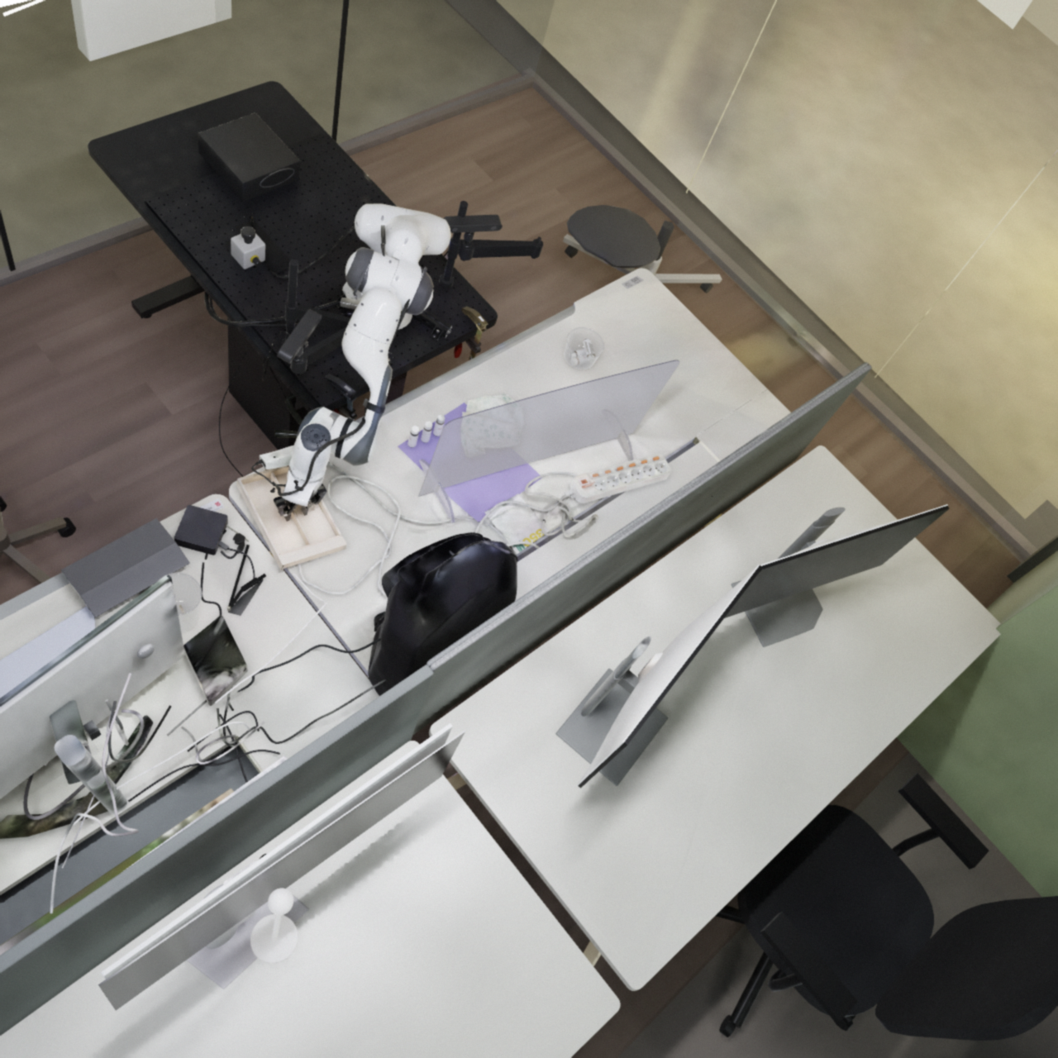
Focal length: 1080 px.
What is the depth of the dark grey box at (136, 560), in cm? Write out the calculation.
Physical size ~ 25.7 cm
Edges: (77, 594), (173, 539)
Apparent size = sqrt((173 - 77)**2 + (594 - 539)**2) = 111 px
Distance = focal length * physical size / apparent size = 1080 * 25.7 / 111 = 250.1 cm
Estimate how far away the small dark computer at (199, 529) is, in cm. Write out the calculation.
Physical size ~ 11.0 cm
Edges: (179, 524), (223, 535)
Apparent size = sqrt((223 - 179)**2 + (535 - 524)**2) = 45 px
Distance = focal length * physical size / apparent size = 1080 * 11.0 / 45 = 264.0 cm
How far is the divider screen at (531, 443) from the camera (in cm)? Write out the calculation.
Physical size ~ 70.7 cm
Edges: (424, 481), (655, 400)
Apparent size = sqrt((655 - 424)**2 + (481 - 400)**2) = 245 px
Distance = focal length * physical size / apparent size = 1080 * 70.7 / 245 = 311.7 cm
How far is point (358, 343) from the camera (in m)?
2.551
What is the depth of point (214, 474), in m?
3.677
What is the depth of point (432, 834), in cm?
252.3
